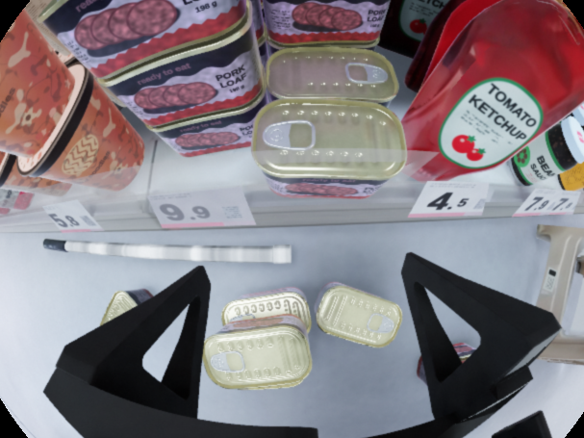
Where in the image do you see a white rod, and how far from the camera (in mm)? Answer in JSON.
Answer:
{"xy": [66, 245], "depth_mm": 304}

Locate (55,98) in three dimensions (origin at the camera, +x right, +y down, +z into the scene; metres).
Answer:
(-0.155, -0.078, 0.085)

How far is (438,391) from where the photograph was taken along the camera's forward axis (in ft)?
0.220

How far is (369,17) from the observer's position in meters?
0.124

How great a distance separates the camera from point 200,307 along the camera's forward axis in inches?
3.88

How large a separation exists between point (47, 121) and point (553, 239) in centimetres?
65.6

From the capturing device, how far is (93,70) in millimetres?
77

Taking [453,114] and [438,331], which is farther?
[453,114]

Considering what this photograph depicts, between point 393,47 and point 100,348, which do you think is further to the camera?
point 393,47

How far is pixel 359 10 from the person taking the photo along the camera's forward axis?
117mm

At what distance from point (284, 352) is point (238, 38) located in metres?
0.225

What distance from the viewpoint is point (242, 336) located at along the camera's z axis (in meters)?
0.188

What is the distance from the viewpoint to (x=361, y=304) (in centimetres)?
24.4

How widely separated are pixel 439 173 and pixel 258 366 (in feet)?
0.743

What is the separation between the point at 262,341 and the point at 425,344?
0.469 feet

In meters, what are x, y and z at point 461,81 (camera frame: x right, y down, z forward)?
(0.096, -0.079, 0.095)

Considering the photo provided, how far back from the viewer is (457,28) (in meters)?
0.082
